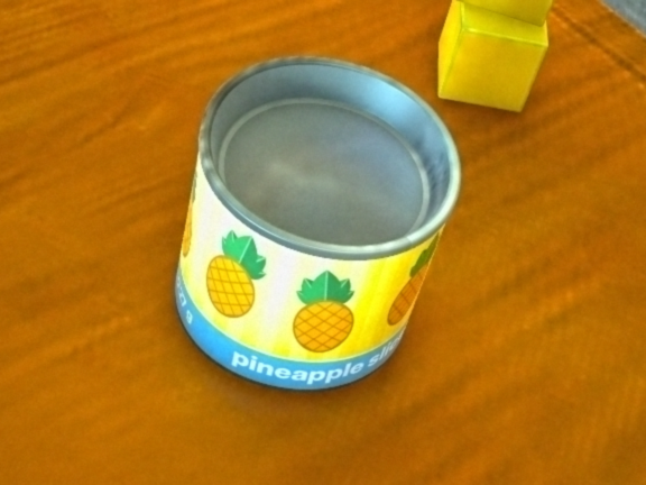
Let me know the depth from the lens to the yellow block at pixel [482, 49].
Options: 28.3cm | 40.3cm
40.3cm
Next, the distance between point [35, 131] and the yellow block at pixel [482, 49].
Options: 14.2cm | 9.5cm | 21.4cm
14.2cm
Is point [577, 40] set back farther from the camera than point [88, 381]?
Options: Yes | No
Yes
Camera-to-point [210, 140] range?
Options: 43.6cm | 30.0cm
30.0cm
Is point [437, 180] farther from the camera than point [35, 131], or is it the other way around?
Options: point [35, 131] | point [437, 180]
point [35, 131]
